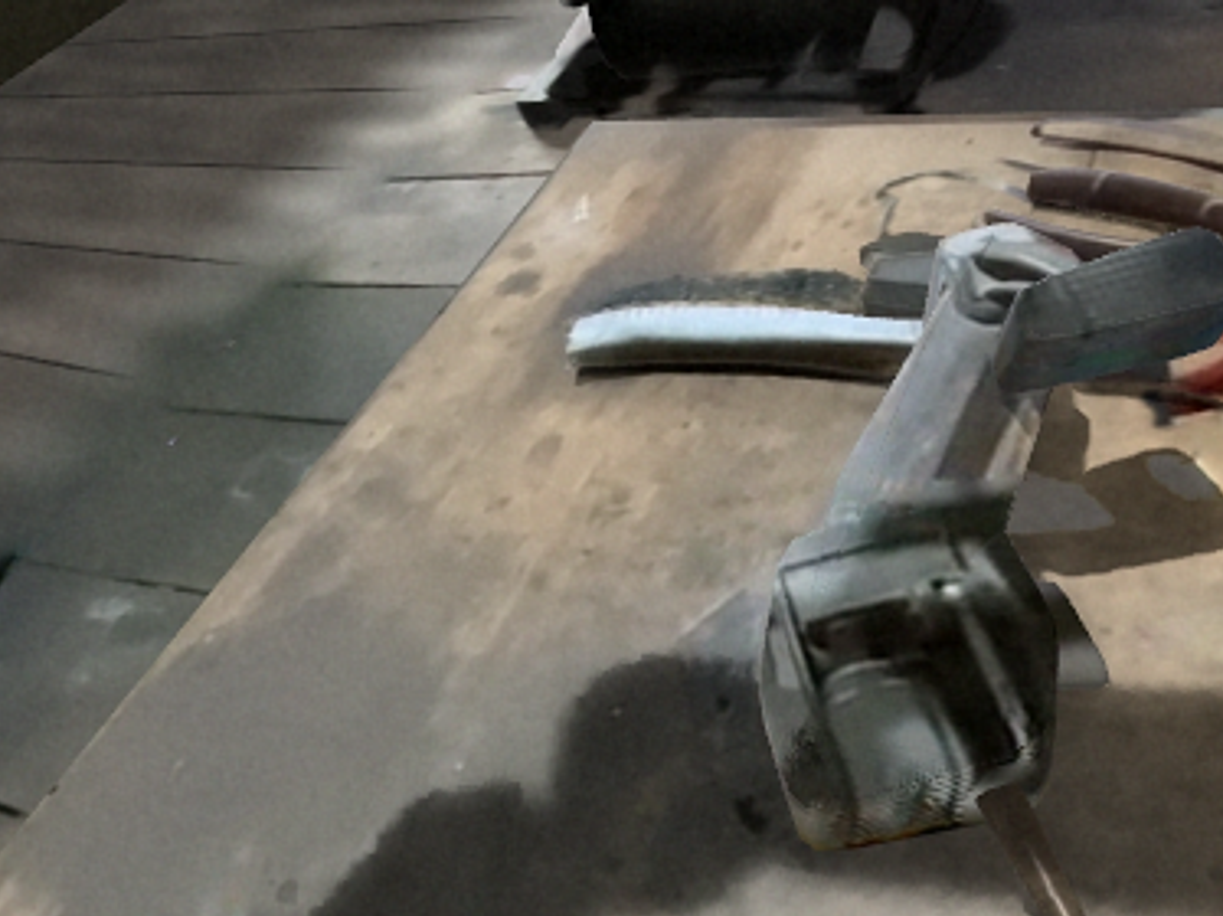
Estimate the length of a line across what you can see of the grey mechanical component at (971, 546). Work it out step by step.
Real size ≈ 17.2 cm
Endpoints: (856, 850), (1080, 261)
Size in the image = √((1080 − 856)² + (850 − 261)²) = 630 px
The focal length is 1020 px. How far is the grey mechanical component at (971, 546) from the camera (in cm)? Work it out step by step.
Distance = focal length × real size / size in the image = 1020 × 17.2 / 630 = 27.8 cm
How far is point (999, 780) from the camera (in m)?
0.264
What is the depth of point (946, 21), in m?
1.046
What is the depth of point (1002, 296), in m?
0.326
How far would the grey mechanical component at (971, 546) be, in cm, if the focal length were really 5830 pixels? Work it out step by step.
Distance = focal length × real size / size in the image = 5830 × 17.2 / 630 = 159.2 cm
